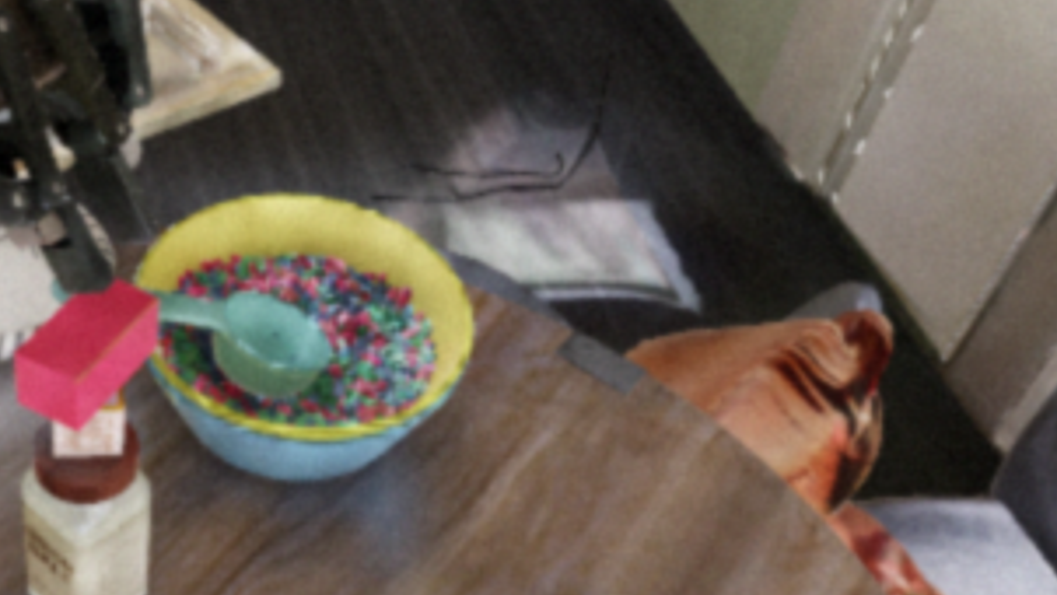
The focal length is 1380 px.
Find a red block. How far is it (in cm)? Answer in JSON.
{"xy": [75, 390], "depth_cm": 52.9}
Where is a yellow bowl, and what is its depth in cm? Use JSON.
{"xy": [306, 232], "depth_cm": 77.2}
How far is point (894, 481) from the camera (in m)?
2.258
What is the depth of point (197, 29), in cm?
142.8
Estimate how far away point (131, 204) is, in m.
0.516
